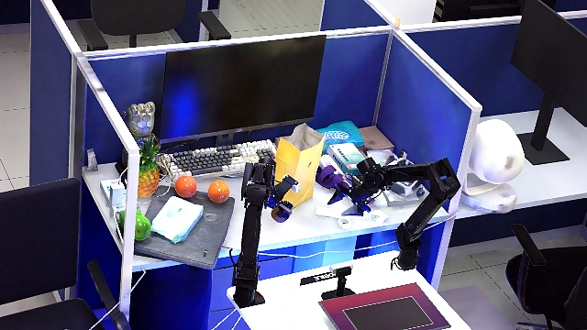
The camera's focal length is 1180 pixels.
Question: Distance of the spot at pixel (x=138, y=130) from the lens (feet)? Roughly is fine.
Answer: From the look of it, the spot at pixel (x=138, y=130) is 14 ft from the camera.

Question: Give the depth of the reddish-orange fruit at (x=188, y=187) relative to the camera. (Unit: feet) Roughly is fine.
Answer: The camera depth at the reddish-orange fruit at (x=188, y=187) is 13 ft.

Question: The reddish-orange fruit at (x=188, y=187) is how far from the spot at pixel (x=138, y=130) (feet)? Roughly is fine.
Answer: The straight-line distance between the spot at pixel (x=138, y=130) and the reddish-orange fruit at (x=188, y=187) is 1 ft.

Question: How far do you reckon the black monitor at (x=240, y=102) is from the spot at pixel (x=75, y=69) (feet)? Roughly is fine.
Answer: Measured point to point, the black monitor at (x=240, y=102) and the spot at pixel (x=75, y=69) are 2 ft apart.

